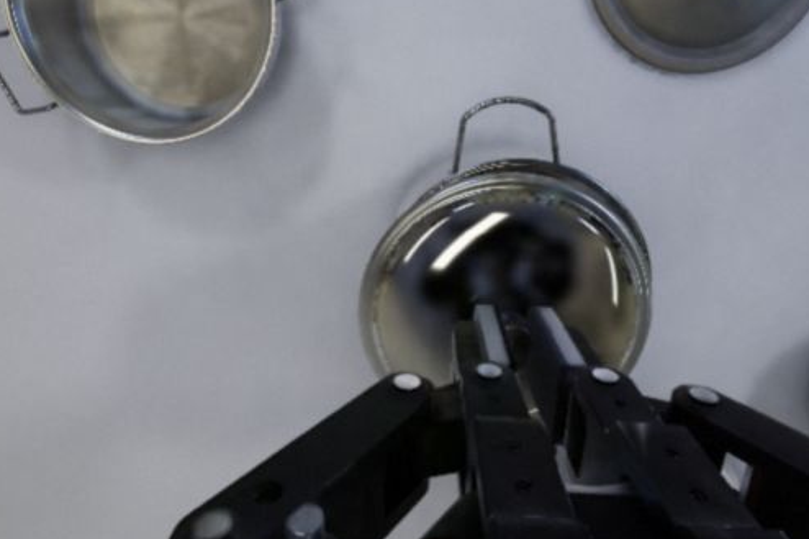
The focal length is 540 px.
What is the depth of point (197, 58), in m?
0.237
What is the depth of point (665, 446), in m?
0.090
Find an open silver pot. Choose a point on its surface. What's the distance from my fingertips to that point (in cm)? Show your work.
Where the fingertips would meet: at (508, 335), depth ≈ 16.4 cm
Open silver pot: at (176, 12), depth ≈ 23.2 cm
Ahead = object depth - fingertip depth = 23.2 - 16.4 = 6.8 cm
Right of the fingertips ≈ -12.9 cm
Down from the fingertips ≈ -12.5 cm
Straight-line distance = √(ahead² + right² + down²) = √(6.8² + (-12.9)² + (-12.5)²) = 19.2 cm
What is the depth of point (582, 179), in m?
0.179
